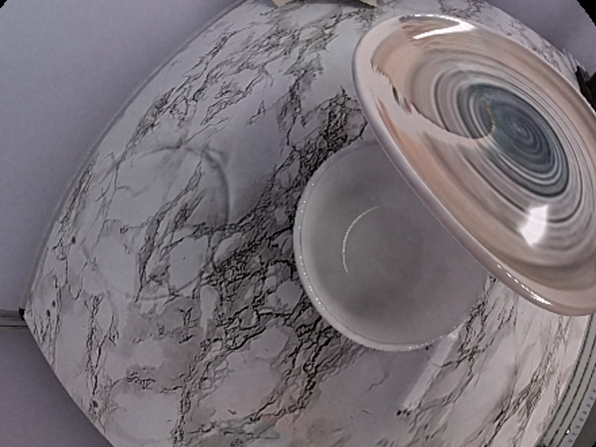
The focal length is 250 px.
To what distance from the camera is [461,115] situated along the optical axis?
0.100 m

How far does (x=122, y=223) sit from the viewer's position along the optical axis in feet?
0.774

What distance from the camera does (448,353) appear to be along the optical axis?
17.4cm

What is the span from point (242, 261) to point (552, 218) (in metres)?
0.218

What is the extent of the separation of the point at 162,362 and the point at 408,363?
0.223m

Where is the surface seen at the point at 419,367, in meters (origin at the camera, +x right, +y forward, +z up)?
(0.104, 0.174, -0.121)

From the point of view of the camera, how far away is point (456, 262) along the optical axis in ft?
0.472

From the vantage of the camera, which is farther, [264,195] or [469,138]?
[264,195]

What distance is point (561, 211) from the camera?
0.076 metres

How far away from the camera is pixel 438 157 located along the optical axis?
91 millimetres

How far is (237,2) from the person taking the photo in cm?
37.4

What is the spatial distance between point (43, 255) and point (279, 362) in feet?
1.220

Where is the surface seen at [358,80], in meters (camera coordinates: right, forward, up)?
(0.024, 0.088, 0.057)

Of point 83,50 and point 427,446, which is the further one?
point 83,50

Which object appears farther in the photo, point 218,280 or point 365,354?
point 218,280

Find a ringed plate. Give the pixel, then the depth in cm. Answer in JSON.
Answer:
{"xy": [423, 97], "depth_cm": 10.5}

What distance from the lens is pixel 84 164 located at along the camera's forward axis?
0.952 feet

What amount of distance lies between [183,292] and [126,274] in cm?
7.5
